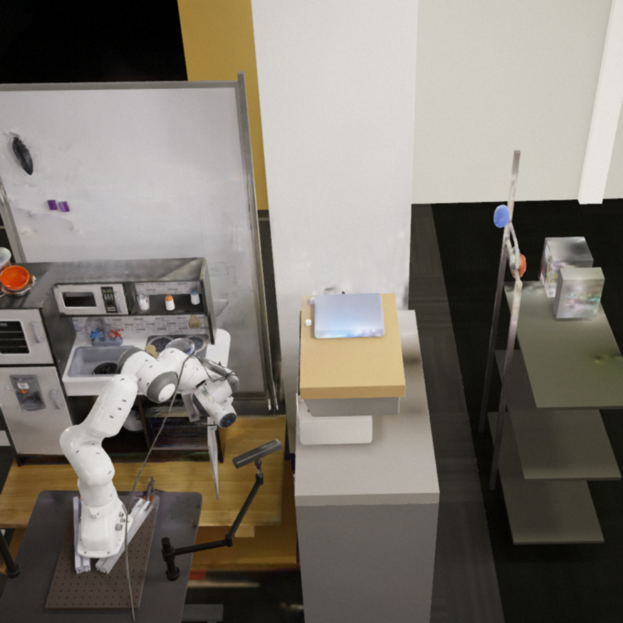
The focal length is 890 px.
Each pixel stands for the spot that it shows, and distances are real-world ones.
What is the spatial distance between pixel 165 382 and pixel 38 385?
39.83 inches

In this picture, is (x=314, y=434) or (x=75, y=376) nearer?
(x=314, y=434)

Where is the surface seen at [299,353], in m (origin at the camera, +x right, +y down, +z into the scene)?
(-0.040, 0.140, 2.975)

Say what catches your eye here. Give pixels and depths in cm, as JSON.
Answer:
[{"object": "microwave door", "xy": [95, 296], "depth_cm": 348.7}, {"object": "orange bowl", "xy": [20, 277], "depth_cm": 344.8}, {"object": "silver-blue rectangular slab", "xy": [347, 318], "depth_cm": 296.3}, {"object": "white rectangular block", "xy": [335, 434], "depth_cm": 292.4}]

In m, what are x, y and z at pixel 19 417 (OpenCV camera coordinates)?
(-1.219, 0.441, 3.706)

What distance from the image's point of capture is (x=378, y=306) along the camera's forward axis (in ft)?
9.859

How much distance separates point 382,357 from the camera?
2864 mm

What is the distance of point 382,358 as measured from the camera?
2860mm

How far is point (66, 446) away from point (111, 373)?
0.820m

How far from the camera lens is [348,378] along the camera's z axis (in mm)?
2795

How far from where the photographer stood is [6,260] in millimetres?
3431

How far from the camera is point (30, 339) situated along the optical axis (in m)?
3.438

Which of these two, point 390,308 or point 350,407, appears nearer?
point 350,407

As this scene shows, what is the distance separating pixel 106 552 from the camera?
296.5cm

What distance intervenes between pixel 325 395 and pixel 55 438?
153.3cm

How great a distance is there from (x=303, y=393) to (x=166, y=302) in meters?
0.973

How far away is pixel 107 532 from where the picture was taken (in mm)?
2953

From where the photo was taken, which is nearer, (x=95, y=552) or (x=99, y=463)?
(x=99, y=463)
